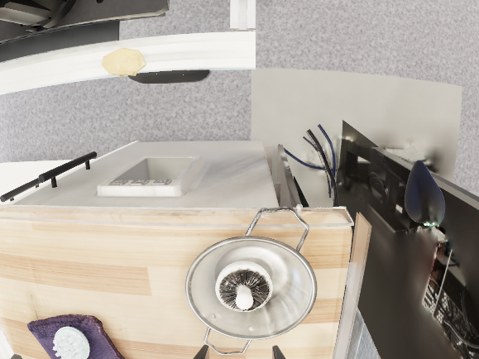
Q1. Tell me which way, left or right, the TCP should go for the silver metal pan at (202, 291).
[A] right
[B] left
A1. B

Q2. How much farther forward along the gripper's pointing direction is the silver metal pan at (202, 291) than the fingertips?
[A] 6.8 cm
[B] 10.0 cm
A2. B

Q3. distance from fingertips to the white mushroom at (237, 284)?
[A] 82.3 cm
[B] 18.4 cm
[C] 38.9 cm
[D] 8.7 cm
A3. D

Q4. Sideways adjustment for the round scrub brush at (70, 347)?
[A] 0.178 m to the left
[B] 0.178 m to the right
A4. A

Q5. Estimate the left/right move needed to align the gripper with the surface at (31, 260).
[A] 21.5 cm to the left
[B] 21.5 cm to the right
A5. A

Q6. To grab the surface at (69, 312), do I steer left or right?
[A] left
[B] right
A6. A

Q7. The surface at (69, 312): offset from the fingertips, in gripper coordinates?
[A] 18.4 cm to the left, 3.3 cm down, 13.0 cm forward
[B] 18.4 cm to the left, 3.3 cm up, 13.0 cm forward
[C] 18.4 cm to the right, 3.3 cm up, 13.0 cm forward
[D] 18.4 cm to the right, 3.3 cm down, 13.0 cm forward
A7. A

